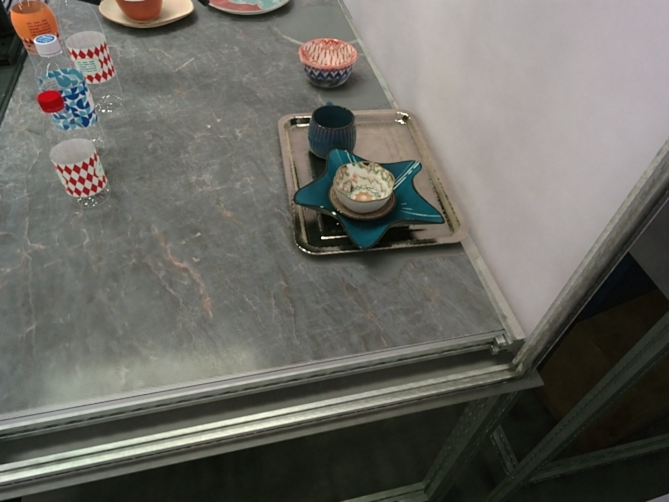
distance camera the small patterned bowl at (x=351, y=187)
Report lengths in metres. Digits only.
0.762

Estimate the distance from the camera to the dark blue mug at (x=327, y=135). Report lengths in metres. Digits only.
0.796

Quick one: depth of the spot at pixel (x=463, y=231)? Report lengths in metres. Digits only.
0.725

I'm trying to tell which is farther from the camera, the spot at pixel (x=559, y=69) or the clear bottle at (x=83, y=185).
clear bottle at (x=83, y=185)

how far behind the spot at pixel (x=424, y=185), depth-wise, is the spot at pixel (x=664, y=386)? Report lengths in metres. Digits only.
0.412

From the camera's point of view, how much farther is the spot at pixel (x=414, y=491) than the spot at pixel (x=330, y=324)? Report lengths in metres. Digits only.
0.467

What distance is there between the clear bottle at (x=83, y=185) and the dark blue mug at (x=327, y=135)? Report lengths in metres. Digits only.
0.372

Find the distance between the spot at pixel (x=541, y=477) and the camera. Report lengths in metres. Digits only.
1.178

